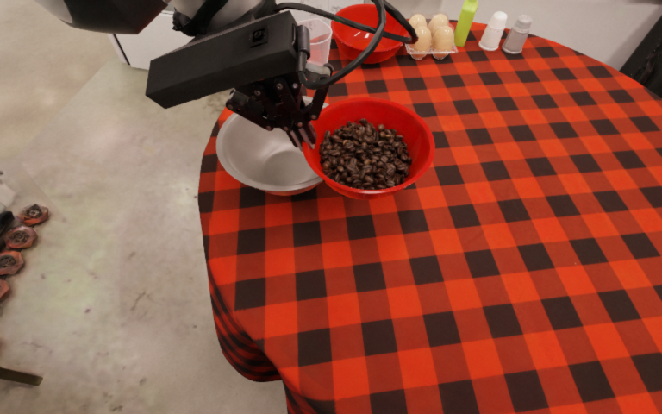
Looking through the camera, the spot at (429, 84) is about 0.736 metres away.
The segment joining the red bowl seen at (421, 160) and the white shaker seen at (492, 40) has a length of 0.514 metres.
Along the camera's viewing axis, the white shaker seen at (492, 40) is 0.791 metres out.
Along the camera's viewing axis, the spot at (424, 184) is 0.588 metres out.
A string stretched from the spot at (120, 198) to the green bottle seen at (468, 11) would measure 1.393 metres.
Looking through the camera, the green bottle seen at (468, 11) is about 0.752 metres away.
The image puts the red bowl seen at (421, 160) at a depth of 0.454 metres.
